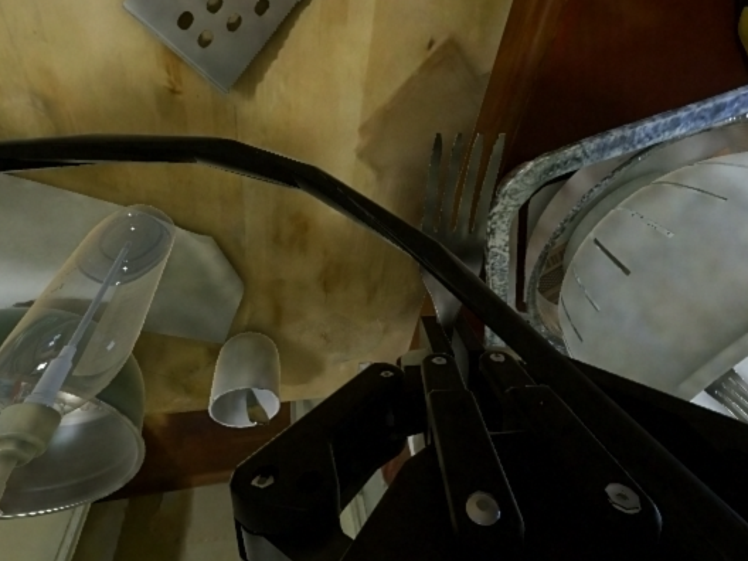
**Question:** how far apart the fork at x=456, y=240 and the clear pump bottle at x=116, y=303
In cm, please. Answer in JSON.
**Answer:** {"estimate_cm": 25.8}

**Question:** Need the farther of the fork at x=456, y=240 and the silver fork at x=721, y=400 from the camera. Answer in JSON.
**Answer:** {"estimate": "silver fork"}

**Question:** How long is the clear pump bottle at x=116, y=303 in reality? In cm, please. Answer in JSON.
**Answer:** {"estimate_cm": 19.3}

